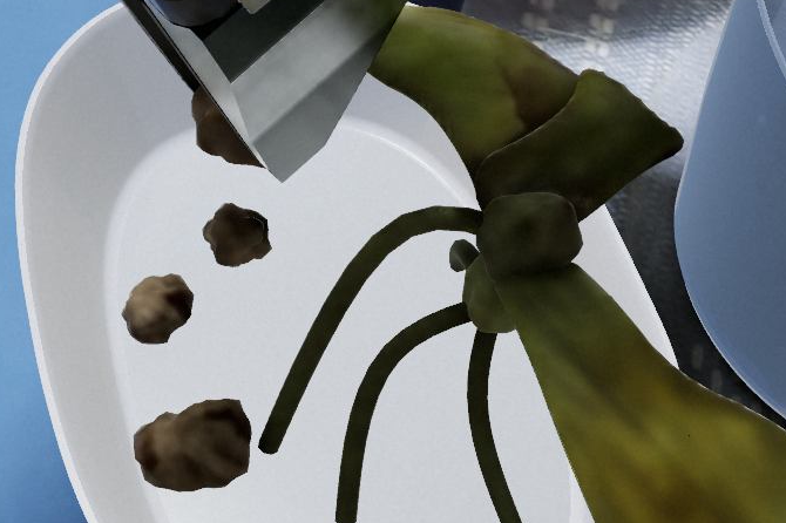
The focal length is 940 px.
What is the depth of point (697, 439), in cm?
14.8
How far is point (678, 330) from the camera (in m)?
0.267
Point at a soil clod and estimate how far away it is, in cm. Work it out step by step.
Position in the image: (164, 446)
Edges: (133, 453), (250, 439)
Apparent size = sqrt((250 - 133)**2 + (453 - 439)**2) = 118 px
True size ~ 2.4 cm
Distance = focal length * true size / apparent size = 940 * 2.4 / 118 = 19.1 cm
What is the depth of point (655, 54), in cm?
32.1
